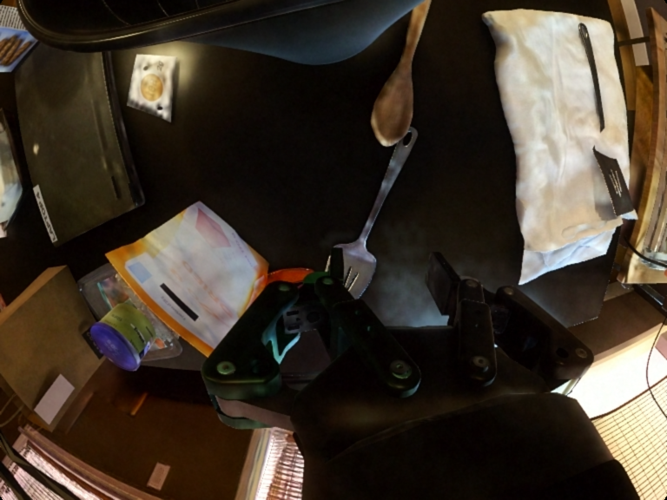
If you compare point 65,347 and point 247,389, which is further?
point 65,347

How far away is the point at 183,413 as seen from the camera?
3.249ft

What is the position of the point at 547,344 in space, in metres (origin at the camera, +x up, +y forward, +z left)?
(-0.036, 0.083, -0.081)

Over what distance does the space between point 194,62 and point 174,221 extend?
0.682 ft

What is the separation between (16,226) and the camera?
0.394 metres

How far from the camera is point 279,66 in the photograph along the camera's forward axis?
0.282 metres

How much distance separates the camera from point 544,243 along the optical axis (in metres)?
0.306

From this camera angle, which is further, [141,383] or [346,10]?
[141,383]

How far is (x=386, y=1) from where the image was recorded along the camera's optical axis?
7.4 cm

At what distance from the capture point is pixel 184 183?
344 mm

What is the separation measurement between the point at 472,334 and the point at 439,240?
0.946ft

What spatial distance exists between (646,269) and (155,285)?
33.84 inches

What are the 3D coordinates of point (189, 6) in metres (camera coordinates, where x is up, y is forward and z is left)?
(0.205, 0.157, 0.121)

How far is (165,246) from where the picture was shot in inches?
10.03

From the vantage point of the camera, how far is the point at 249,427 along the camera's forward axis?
79 mm

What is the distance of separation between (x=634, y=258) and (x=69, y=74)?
3.544 ft

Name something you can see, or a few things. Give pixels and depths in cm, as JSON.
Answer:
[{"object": "closed laptop", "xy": [56, 140], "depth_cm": 29.3}, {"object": "large white folded cloth", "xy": [554, 235], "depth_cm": 30.1}, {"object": "wooden spoon", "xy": [399, 103], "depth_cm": 28.7}, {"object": "small white packet", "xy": [158, 91], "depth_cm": 28.9}]

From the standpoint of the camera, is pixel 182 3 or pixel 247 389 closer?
pixel 247 389
